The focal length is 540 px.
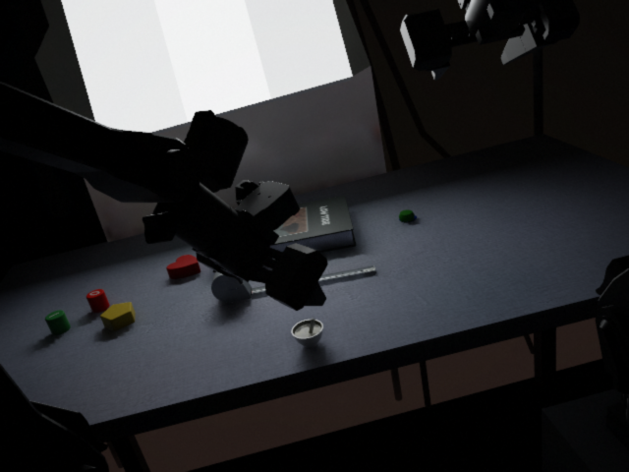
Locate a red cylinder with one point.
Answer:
(100, 297)

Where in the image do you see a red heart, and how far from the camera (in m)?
(191, 263), 0.922 m

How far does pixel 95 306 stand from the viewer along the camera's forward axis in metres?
0.861

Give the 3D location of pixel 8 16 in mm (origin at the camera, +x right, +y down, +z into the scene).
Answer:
(-586, -421, 1025)

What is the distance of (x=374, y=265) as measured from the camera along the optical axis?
83.8 cm

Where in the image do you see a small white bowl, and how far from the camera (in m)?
(307, 338), 0.657 m

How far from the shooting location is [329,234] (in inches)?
35.29

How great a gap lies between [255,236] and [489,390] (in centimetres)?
124.8

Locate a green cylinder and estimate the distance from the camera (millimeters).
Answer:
[61,325], 823 millimeters

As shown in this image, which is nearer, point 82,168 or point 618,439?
point 82,168

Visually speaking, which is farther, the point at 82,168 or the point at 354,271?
the point at 354,271

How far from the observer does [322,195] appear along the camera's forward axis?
1155 millimetres

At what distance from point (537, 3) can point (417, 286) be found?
38.7 centimetres

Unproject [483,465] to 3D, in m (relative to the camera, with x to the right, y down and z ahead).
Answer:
(0.425, 0.579, 1.350)

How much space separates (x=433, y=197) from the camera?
3.388ft

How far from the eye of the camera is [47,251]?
1.179 meters

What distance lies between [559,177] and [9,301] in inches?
40.92

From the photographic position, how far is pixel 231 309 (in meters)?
0.799

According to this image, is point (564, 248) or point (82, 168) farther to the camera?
point (564, 248)

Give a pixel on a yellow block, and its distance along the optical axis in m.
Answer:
[125, 317], 0.806 m

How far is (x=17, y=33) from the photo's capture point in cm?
103.7

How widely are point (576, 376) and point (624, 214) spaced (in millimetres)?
898
